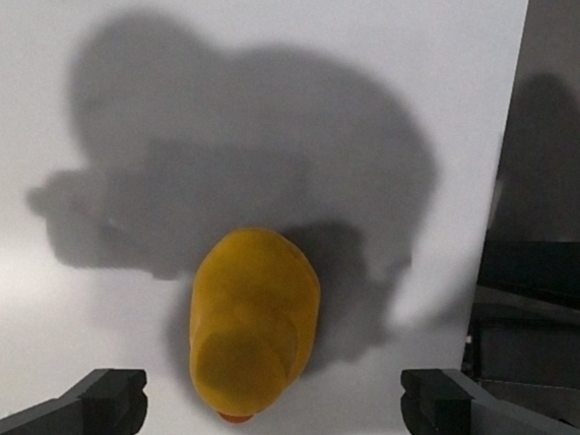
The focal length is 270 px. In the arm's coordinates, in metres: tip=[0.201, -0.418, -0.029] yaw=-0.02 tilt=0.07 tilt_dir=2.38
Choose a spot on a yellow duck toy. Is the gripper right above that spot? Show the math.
Yellow duck toy: pixel (251, 343)
Spot straight below the gripper: (273, 363)
Offset right in the picture ≈ -0.008 m
Offset up in the picture ≈ 0.008 m
Picture right, in the arm's axes = (cos(yaw), sin(yaw)) = (cos(-0.02), sin(-0.02)) = (1.000, -0.020)
Picture up, in the arm's axes = (-sin(yaw), cos(yaw)) = (0.020, 1.000)
Move = offset right × picture right + offset up × picture up = -0.008 × (1.000, -0.020) + 0.008 × (0.020, 1.000) = (-0.008, 0.008) m
Target = tip + move = (0.201, -0.418) + (-0.008, 0.008) = (0.193, -0.410) m
Length of the move = √((-0.008)² + 0.008²) = 0.011 m
Lined up (within 0.02 m)? 0.011 < 0.02, so yes
